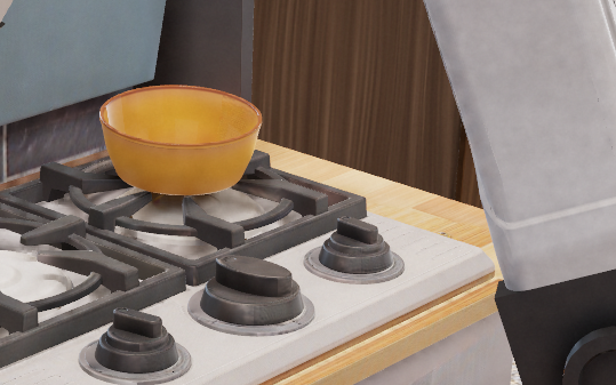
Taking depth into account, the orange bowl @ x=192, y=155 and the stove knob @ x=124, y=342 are 161mm apart.
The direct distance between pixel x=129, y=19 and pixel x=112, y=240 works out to 170mm.
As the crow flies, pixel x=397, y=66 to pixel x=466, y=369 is 656mm.
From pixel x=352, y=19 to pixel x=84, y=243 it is 656mm.
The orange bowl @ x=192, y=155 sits 1065mm from the camera.
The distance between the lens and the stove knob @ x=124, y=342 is 928mm.
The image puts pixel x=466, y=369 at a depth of 1090mm.
